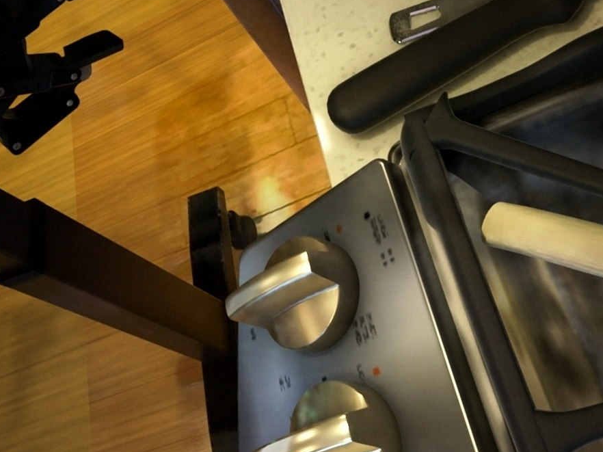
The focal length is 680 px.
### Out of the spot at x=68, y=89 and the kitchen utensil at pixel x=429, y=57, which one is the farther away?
The spot at x=68, y=89

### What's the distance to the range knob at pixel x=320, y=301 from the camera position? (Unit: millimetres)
Approx. 298 millimetres

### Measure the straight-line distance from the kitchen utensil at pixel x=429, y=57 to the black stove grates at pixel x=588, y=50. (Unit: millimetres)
Approx. 81 millimetres

